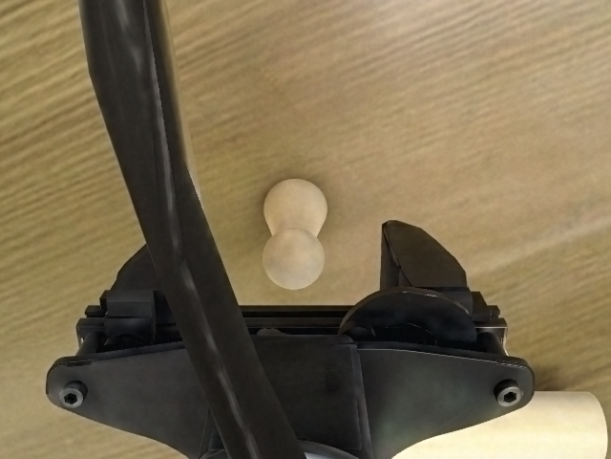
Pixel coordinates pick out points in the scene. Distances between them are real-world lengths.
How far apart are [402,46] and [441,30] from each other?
0.59 inches

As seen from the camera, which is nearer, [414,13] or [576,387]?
[414,13]

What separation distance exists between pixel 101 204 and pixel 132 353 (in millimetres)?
142

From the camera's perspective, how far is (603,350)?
0.29 m

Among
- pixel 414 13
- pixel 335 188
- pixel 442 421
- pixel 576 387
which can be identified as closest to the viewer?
pixel 442 421

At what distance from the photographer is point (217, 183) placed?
26.5cm

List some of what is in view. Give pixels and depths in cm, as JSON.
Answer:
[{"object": "plain pawn", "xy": [287, 260], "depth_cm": 21.2}]

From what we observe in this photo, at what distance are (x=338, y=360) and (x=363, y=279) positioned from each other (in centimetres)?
15.0

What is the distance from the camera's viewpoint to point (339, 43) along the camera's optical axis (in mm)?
246

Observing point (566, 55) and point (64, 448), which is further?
point (64, 448)

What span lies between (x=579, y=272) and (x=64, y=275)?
21.3 centimetres

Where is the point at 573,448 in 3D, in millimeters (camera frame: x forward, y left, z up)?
(257, -102, -83)

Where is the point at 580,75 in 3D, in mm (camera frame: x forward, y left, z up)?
(250, -102, 57)

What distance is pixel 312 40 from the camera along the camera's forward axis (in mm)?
246

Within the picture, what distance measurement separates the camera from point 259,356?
0.436 feet

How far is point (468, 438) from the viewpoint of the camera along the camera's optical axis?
256 millimetres

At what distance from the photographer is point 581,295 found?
283 mm

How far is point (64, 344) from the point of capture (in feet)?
0.95
